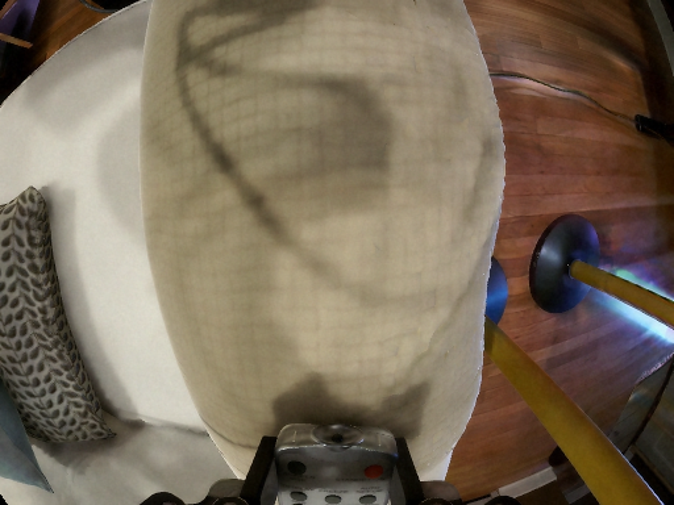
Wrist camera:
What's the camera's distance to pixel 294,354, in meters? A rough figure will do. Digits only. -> 0.09
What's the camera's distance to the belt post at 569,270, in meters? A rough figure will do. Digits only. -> 0.73
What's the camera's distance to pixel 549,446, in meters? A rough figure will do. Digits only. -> 1.02
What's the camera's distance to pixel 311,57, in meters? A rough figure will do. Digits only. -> 0.08
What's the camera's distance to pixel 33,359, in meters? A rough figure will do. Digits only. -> 0.22
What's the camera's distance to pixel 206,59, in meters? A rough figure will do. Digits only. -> 0.08
